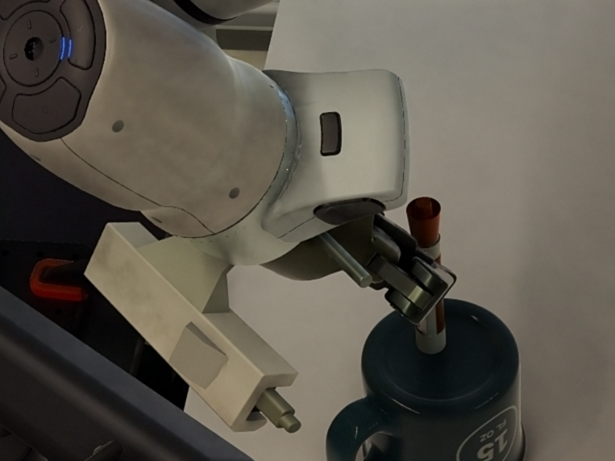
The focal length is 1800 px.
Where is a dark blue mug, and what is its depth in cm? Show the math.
Position in the image: (421, 451)
Opposite edges: (347, 404), (520, 404)
Apparent span = 520 - 347 = 173 px
True span ≈ 10.5 cm
Depth = focal length · true span / apparent span = 1800 · 10.5 / 173 = 109.2 cm
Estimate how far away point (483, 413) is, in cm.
105.5
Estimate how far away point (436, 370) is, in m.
1.074
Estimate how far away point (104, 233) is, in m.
0.933
